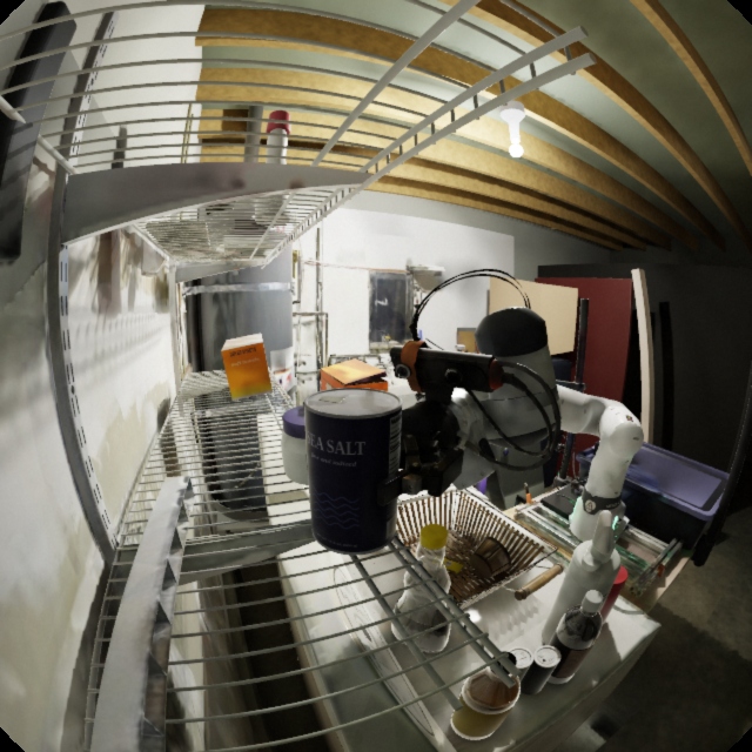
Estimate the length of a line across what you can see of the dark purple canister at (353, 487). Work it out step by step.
Physical span ≈ 15.7 cm
Edges: (353, 387), (353, 555)
Apparent span = 555 - 387 = 168 px
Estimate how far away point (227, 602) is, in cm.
129.1
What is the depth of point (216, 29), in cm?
69.3
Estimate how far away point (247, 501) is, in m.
1.615
